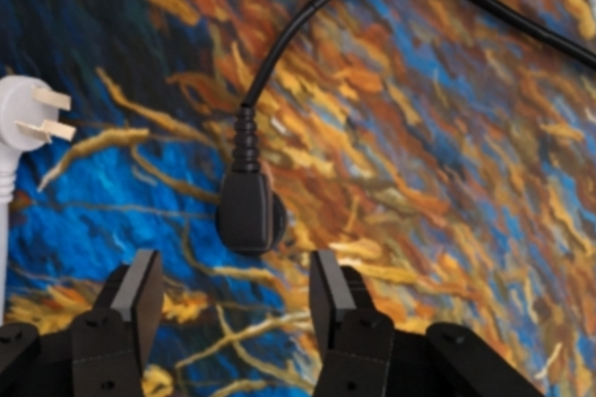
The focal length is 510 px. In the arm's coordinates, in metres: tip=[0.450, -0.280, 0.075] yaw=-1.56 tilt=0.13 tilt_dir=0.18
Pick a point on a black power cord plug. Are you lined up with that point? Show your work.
Black power cord plug: at (254, 200)
Where the gripper would land: (240, 237)
Offset right in the image ≈ 0.005 m
Offset up in the image ≈ 0.015 m
Image right, in the arm's axes = (cos(yaw), sin(yaw)) = (cos(-1.56), sin(-1.56)) = (0.011, -1.000)
Image up, in the arm's axes = (-sin(yaw), cos(yaw)) = (1.000, 0.011)
Move = offset right * image right + offset up * image up = 0.005 * (0.011, -1.000) + 0.015 * (1.000, 0.011) = (0.015, -0.005) m
Target = tip + move = (0.450, -0.280) + (0.015, -0.005) = (0.465, -0.285) m
Length of the move = sqrt(0.015^2 + (-0.005)^2) = 0.016 m
Lined up (within 0.02 m)? 0.016 < 0.02, so yes
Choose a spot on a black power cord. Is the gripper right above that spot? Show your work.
Black power cord: at (486, 2)
Where the gripper would land: (240, 237)
Offset right in the image ≈ 0.104 m
Offset up in the image ≈ 0.094 m
Image right, in the arm's axes = (cos(yaw), sin(yaw)) = (cos(-1.56), sin(-1.56)) = (0.011, -1.000)
Image up, in the arm's axes = (-sin(yaw), cos(yaw)) = (1.000, 0.011)
Move = offset right * image right + offset up * image up = 0.104 * (0.011, -1.000) + 0.094 * (1.000, 0.011) = (0.095, -0.103) m
Target = tip + move = (0.450, -0.280) + (0.095, -0.103) = (0.545, -0.383) m
Length of the move = sqrt(0.095^2 + (-0.103)^2) = 0.140 m
Lined up (within 0.02 m)? 0.140 >= 0.02, so no
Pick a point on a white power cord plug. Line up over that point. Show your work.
White power cord plug: at (24, 122)
Where the gripper would land: (240, 237)
Offset right in the image ≈ -0.095 m
Offset up in the image ≈ 0.045 m
Image right, in the arm's axes = (cos(yaw), sin(yaw)) = (cos(-1.56), sin(-1.56)) = (0.011, -1.000)
Image up, in the arm's axes = (-sin(yaw), cos(yaw)) = (1.000, 0.011)
Move = offset right * image right + offset up * image up = -0.095 * (0.011, -1.000) + 0.045 * (1.000, 0.011) = (0.044, 0.095) m
Target = tip + move = (0.450, -0.280) + (0.044, 0.095) = (0.494, -0.185) m
Length of the move = sqrt(0.044^2 + 0.095^2) = 0.105 m
Already lined up (within 0.02 m)? 0.105 >= 0.02, so no
